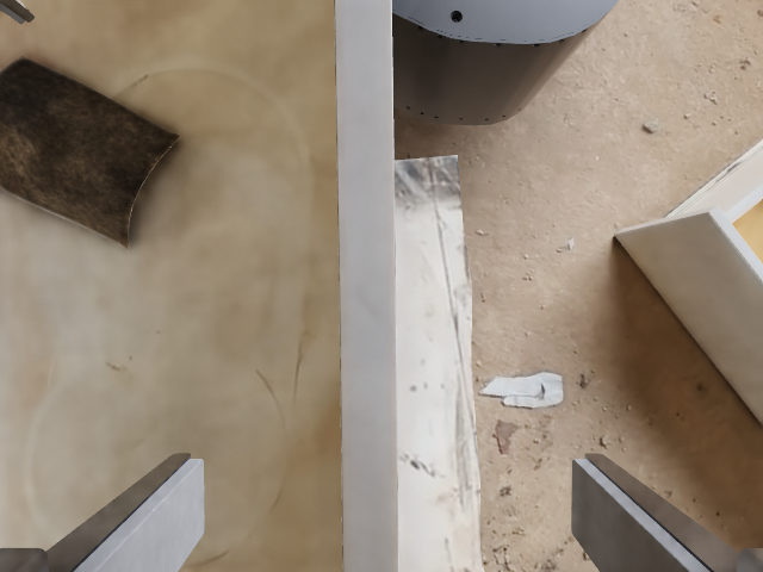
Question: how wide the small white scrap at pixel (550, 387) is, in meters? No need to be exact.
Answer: 0.05 meters

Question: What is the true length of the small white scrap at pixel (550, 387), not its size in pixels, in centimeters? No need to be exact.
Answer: 13 centimeters

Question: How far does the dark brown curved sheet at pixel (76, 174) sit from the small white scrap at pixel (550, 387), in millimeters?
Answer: 831 millimeters

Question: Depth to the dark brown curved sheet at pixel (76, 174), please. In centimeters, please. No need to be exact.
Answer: 35 centimeters

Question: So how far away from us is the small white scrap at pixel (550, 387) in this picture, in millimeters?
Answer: 927 millimeters

